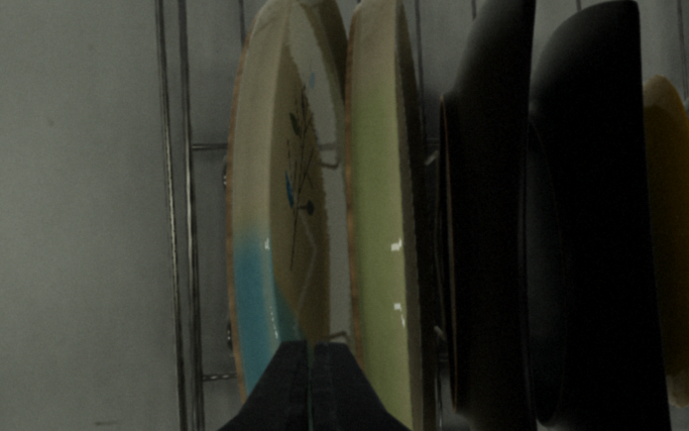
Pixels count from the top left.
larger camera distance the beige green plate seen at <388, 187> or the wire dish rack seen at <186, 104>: The wire dish rack
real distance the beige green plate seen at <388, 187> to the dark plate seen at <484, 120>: 5.5 centimetres
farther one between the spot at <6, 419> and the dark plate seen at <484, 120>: The spot at <6, 419>
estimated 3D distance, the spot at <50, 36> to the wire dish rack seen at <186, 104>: 9.3 centimetres
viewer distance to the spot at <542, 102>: 33.0 centimetres
